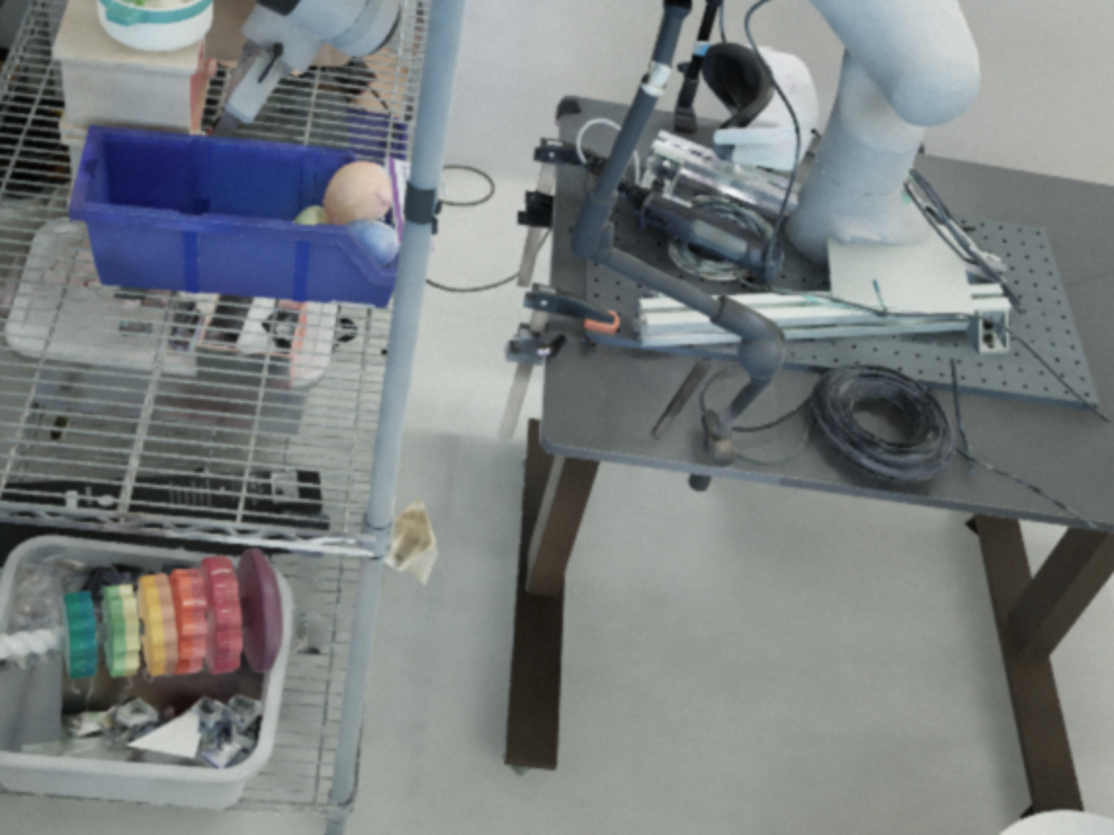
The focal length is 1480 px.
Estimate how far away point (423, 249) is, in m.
1.210
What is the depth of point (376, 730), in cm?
211.2
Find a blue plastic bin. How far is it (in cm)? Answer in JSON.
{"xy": [128, 202], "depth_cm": 168.7}
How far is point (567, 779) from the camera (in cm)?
211.0
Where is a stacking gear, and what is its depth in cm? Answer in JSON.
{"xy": [192, 624], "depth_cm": 177.5}
